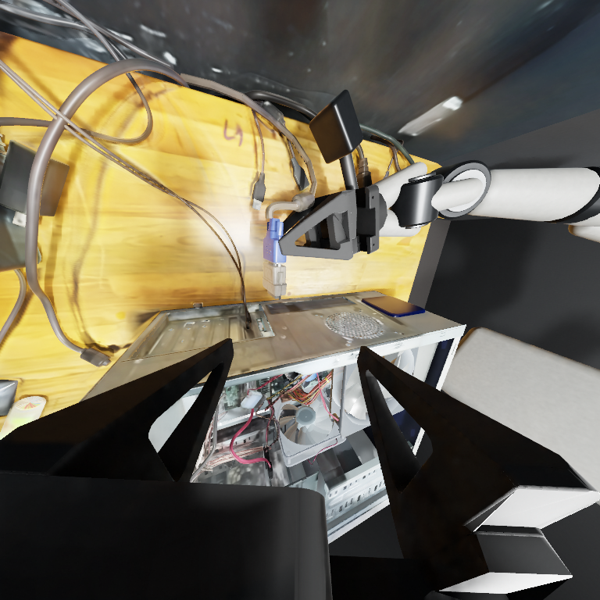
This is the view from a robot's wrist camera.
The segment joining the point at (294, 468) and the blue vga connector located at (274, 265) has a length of 489 mm.
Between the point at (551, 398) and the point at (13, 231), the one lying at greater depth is the point at (551, 398).
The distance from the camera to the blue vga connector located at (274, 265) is 182 mm.
